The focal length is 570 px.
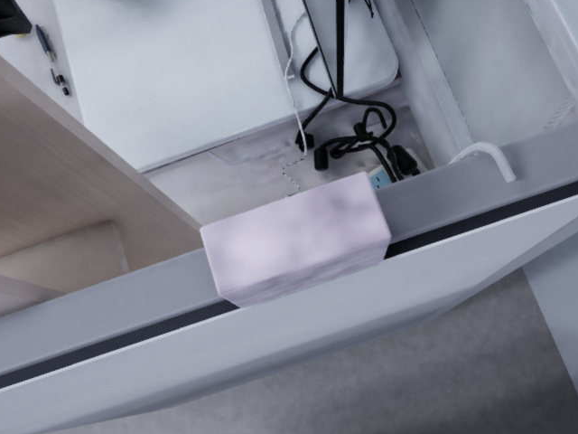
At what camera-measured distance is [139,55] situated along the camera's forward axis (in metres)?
0.838

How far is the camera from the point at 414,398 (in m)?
1.430

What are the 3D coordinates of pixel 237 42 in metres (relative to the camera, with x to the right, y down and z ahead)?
(-0.075, -0.253, 0.828)

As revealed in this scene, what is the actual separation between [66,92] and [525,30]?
0.687 meters

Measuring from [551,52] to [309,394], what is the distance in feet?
3.969

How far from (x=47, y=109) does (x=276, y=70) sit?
0.506m

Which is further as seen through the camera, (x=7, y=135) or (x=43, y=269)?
(x=43, y=269)

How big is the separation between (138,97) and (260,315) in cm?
53.0

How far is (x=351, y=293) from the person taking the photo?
0.436 m

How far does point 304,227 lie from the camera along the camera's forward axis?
287 mm

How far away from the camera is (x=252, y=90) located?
0.805 meters

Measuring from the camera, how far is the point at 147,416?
58.37 inches

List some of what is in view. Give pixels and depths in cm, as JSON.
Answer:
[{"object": "small pale pink box", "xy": [321, 219], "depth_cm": 28.7}, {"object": "pen", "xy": [49, 55], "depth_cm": 90.4}]

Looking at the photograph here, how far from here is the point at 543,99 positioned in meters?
0.461

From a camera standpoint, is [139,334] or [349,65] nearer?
[139,334]

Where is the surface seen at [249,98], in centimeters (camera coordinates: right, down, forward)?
(-5.5, -16.7, 80.3)

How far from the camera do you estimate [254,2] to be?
84.2cm

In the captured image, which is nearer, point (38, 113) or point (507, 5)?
point (38, 113)
